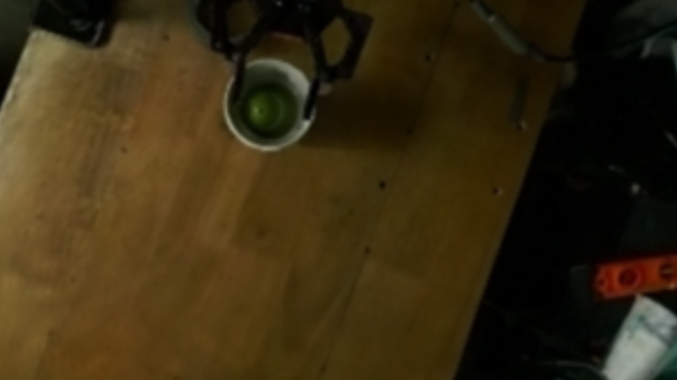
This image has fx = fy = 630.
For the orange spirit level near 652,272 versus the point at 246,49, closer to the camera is the point at 246,49.
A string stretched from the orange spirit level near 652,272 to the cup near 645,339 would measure 9.2cm.
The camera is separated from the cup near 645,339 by 80.2cm.
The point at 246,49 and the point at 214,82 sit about 18.8cm from each other.
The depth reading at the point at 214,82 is 71.9cm.
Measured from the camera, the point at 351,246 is 74.0cm away.
